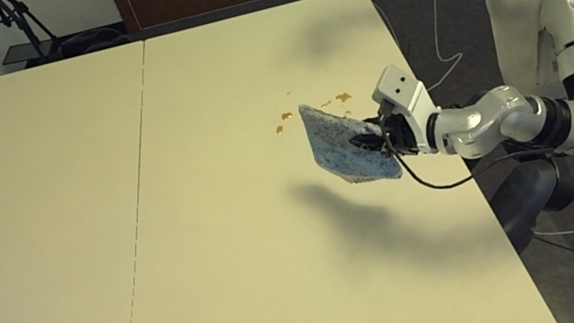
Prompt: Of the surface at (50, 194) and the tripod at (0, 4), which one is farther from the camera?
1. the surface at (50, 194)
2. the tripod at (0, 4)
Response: 2

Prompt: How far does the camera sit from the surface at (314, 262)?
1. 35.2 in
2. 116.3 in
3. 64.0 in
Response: 1

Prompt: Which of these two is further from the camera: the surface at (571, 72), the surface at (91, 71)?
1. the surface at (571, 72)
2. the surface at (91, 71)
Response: 2

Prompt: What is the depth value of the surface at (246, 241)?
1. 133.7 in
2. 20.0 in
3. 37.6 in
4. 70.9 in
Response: 3

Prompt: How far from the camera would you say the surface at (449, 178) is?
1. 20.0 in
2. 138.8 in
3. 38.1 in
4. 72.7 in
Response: 3

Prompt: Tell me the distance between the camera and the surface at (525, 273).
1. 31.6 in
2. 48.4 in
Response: 1

